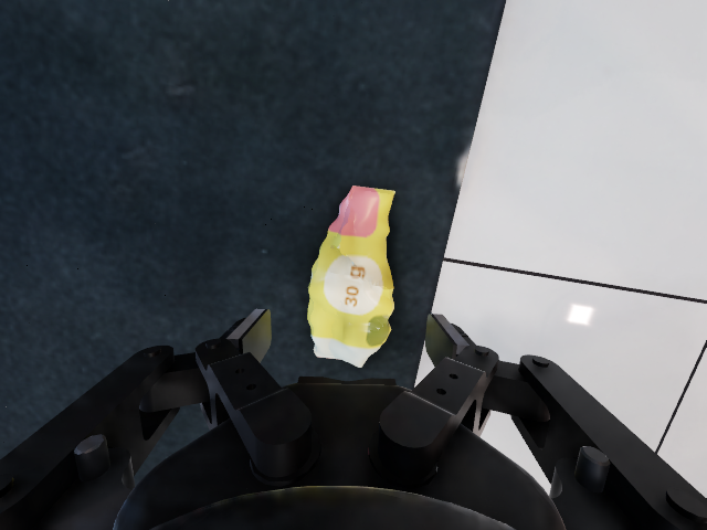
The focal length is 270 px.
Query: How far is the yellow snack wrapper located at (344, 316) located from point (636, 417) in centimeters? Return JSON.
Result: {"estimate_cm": 27.8}
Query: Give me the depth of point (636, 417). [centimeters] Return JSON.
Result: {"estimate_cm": 23.5}
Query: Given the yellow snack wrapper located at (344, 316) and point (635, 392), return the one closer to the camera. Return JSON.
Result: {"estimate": "yellow snack wrapper located at (344, 316)"}
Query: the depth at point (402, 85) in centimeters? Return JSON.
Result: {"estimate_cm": 18.0}
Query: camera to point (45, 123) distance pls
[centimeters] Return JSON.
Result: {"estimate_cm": 18.4}
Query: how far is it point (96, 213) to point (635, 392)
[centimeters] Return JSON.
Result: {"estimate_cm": 45.8}
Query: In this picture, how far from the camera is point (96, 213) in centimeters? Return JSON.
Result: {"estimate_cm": 19.7}
